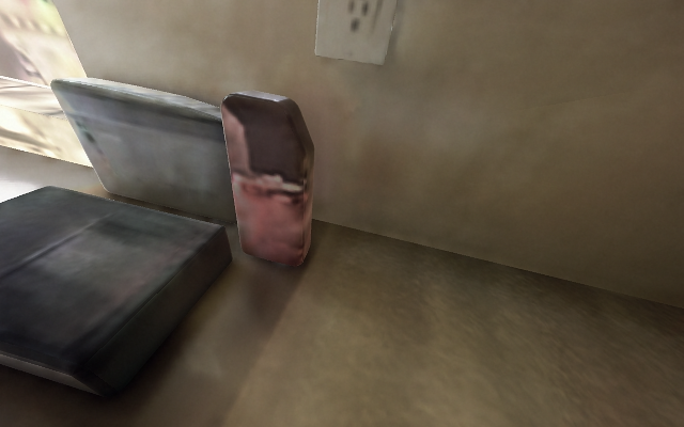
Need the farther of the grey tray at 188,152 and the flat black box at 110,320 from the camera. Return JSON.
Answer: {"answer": "grey tray"}
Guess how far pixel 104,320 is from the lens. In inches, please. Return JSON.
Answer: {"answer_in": 5.3}
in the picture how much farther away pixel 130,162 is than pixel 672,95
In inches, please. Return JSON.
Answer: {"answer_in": 3.2}
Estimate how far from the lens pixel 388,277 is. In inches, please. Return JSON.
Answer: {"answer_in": 10.0}
